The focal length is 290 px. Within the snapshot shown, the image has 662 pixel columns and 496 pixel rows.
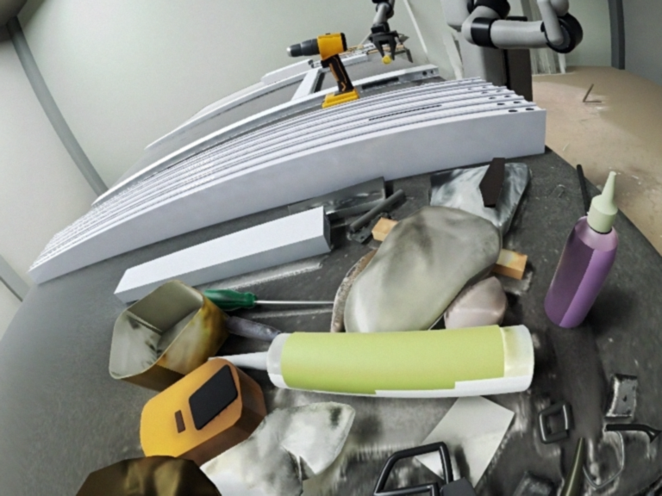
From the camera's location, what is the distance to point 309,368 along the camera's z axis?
210 mm

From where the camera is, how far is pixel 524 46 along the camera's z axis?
464 millimetres

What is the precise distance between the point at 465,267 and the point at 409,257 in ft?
0.172

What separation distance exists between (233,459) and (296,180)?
403 mm

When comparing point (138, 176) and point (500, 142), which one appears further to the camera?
point (138, 176)

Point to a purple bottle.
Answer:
(596, 254)

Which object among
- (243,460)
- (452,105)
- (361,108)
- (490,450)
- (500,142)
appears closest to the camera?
(490,450)

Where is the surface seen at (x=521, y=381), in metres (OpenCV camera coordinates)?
(0.129, 0.090, 0.153)

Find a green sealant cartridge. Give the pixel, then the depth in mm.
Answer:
(388, 364), 189 mm

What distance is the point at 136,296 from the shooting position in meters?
0.444

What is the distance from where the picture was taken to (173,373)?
0.260 metres

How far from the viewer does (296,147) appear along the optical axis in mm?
487

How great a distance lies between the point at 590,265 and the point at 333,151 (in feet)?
1.215

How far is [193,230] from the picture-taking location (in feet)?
1.840

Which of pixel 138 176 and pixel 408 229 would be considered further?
pixel 138 176

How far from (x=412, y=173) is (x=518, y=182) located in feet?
0.556

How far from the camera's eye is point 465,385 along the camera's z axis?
0.552 feet

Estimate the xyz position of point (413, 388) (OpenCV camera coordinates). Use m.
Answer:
(0.057, 0.098, 0.182)

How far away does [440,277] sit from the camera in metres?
0.235
